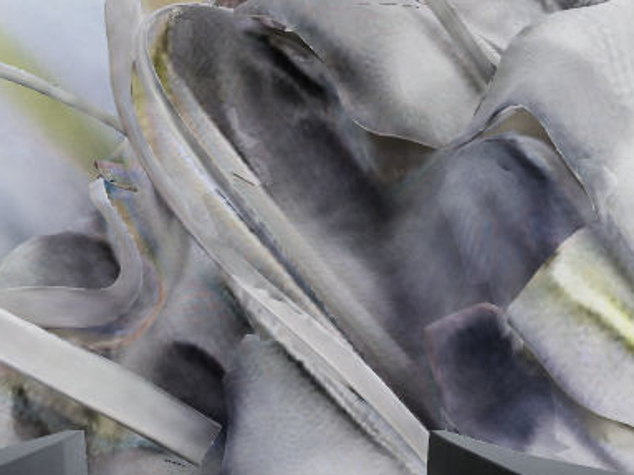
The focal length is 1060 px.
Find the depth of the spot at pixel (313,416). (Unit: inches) approximately 11.9 in
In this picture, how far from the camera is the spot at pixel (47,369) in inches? approximately 11.6 in
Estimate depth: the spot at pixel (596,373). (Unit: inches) approximately 11.4 in
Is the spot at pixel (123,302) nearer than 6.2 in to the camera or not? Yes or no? no
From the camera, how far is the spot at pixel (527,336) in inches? approximately 11.6 in
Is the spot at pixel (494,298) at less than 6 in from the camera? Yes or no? no
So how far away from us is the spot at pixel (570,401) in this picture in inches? approximately 12.7 in
